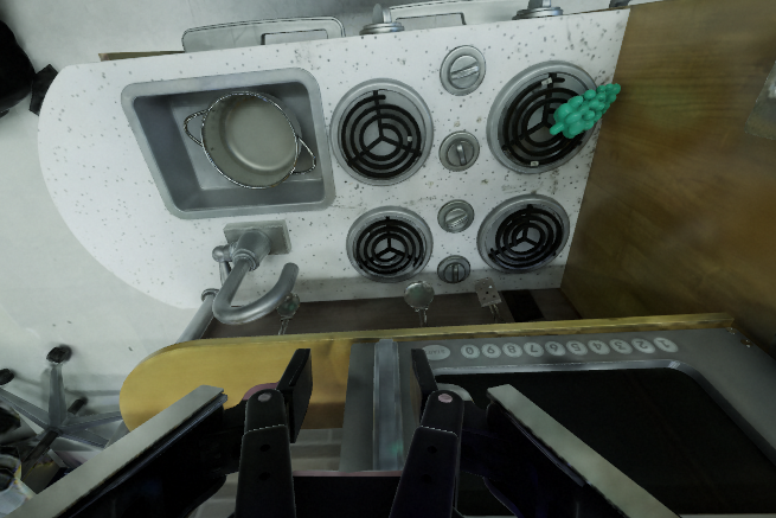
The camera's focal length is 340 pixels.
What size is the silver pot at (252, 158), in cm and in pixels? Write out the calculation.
True size ≈ 13.4 cm
Opposite edges: (209, 161), (296, 118)
Apparent size = √((296 − 209)² + (161 − 118)²) = 97 px
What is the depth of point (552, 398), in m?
0.239
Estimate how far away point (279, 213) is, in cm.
50.3
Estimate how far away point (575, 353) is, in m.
0.261
